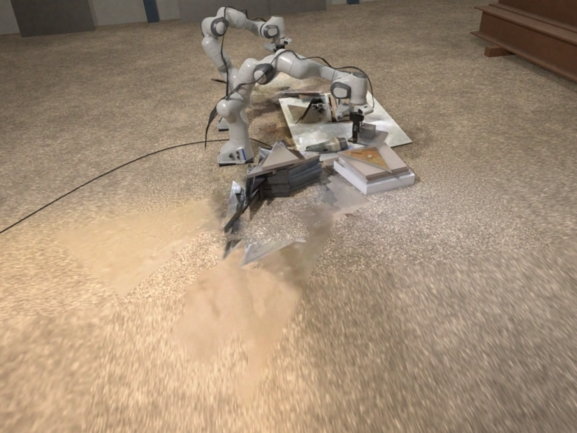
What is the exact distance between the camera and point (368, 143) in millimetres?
2694

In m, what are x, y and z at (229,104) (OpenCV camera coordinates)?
(-0.322, -0.608, 2.399)

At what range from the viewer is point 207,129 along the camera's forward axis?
2.510 meters

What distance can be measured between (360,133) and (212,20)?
1.120 m

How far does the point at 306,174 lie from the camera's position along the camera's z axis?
7.662 ft

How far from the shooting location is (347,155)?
7.657 ft

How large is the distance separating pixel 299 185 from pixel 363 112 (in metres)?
0.503

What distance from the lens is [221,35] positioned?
2.676 m

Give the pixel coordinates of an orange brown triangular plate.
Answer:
(378,161)

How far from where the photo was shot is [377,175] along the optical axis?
221.2 cm

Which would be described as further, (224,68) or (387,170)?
(224,68)

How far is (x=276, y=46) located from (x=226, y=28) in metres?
0.441

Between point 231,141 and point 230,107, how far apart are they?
0.245 metres

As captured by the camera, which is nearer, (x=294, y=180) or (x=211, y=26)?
(x=294, y=180)

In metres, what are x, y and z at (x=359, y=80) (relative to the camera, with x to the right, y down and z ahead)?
(0.335, -0.639, 2.073)

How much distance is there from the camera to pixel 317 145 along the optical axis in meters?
2.614

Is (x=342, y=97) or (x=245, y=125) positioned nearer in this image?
(x=342, y=97)

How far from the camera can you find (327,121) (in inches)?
118.43
